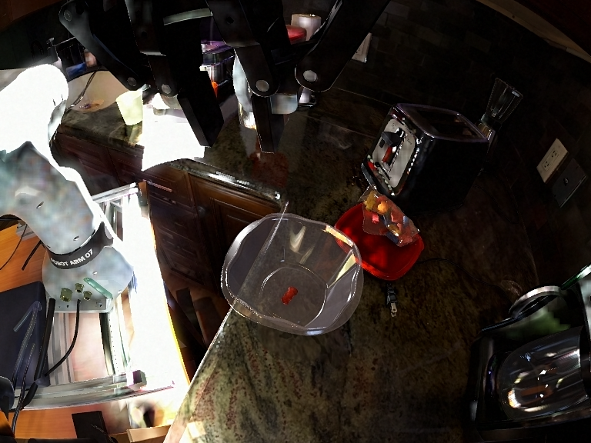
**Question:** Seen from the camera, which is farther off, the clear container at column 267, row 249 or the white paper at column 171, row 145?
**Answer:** the white paper

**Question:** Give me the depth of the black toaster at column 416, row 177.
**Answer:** 448 millimeters

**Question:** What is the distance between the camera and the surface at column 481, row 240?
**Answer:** 510 millimeters

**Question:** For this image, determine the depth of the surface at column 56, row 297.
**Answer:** 344 millimeters

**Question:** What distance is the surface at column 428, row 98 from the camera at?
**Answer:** 819 millimeters

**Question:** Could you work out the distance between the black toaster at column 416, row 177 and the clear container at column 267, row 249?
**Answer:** 297 millimeters

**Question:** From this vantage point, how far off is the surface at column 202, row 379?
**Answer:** 293 millimeters

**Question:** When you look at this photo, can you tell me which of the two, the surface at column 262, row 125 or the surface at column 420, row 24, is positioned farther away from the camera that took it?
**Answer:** the surface at column 420, row 24

